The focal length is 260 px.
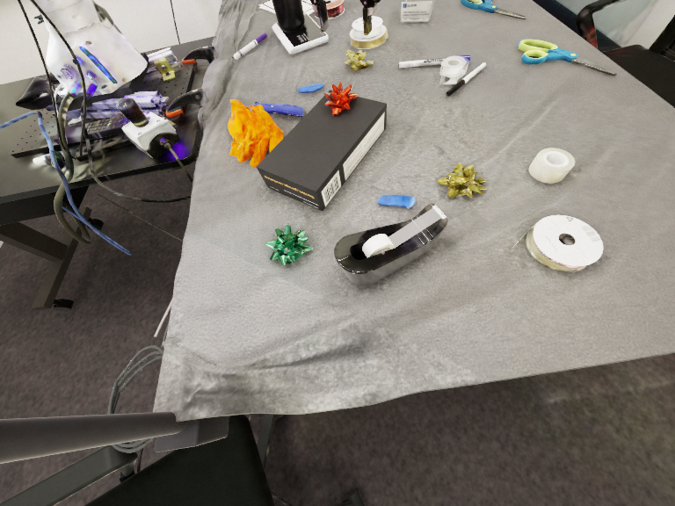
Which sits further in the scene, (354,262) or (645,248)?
(645,248)

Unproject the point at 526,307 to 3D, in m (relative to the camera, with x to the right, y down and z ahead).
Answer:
(0.248, 0.072, 0.342)

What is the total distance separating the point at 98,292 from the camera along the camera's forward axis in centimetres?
130.8

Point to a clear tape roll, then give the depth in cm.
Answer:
(550,169), 40.9 cm

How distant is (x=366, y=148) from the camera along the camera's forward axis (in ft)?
1.651

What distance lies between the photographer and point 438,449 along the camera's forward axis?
2.781ft

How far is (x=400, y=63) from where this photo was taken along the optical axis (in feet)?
2.077

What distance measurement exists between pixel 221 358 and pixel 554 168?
576 mm

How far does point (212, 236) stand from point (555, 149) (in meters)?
0.600

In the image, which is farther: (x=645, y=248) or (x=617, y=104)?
(x=617, y=104)

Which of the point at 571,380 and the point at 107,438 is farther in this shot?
the point at 571,380

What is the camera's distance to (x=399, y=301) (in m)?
0.367

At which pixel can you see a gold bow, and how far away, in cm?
[359, 63], 64.6 cm

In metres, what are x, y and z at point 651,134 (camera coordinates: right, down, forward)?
(0.544, -0.205, 0.450)

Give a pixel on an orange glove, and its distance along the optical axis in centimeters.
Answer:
[245, 145], 54.6 centimeters

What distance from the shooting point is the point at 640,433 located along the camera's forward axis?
2.638 ft

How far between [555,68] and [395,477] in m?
1.184

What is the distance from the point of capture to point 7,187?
61.3 centimetres

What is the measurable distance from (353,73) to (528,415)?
1.175 m

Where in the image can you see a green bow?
[287,250]

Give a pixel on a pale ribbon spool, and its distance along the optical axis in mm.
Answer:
(555, 257), 347 mm

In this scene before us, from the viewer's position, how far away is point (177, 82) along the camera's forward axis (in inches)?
28.61

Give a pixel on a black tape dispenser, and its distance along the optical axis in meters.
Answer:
[427,222], 0.352 meters
